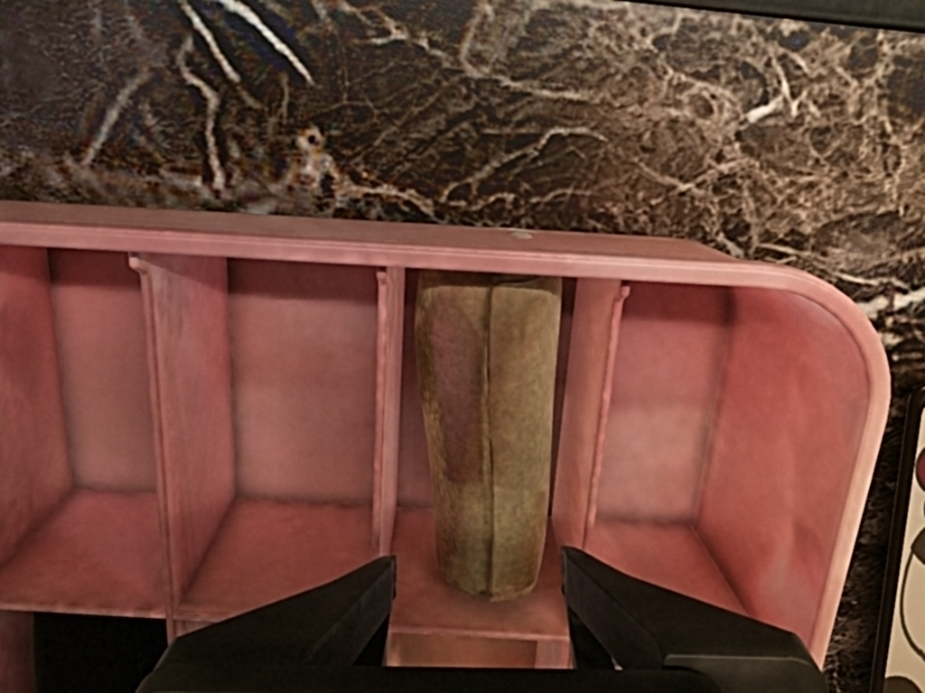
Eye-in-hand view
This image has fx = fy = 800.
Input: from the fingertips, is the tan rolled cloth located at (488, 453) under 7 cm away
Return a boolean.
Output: true
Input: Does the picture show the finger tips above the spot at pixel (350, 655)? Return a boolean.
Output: true
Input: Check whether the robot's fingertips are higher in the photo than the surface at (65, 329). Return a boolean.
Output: false
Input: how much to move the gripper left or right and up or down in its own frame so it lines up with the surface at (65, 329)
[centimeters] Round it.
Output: left 14 cm; up 3 cm
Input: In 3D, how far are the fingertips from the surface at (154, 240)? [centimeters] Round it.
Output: ~10 cm
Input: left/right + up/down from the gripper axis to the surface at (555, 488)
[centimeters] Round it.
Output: right 3 cm; down 3 cm
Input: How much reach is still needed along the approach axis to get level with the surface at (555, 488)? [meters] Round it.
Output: ~0.11 m
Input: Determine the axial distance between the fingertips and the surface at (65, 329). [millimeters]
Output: ~111 mm
